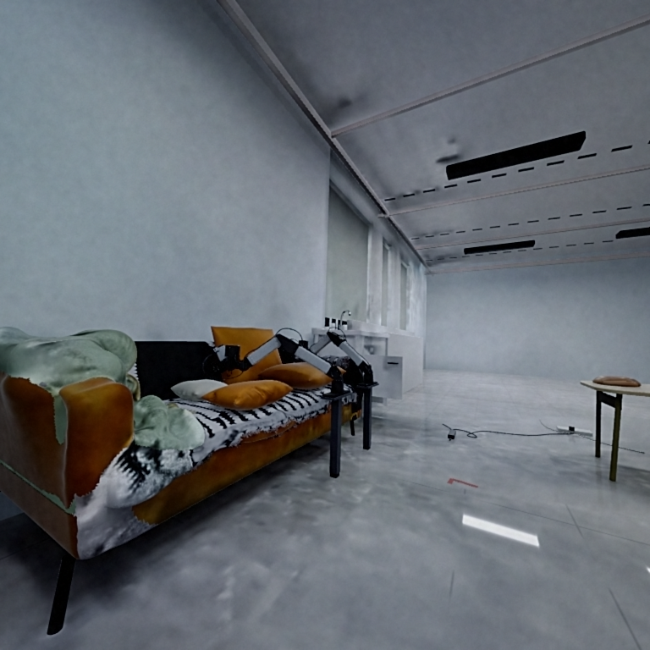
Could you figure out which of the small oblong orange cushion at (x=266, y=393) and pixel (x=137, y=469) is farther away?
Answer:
small oblong orange cushion at (x=266, y=393)
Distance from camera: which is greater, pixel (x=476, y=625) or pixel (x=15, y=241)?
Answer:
pixel (x=15, y=241)
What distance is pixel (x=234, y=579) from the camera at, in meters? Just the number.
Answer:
0.823
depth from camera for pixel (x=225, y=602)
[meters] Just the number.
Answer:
0.750
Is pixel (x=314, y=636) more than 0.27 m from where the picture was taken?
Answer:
Yes
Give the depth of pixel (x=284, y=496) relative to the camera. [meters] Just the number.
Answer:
1.270
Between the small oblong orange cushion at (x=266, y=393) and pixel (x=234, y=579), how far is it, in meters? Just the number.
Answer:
0.608
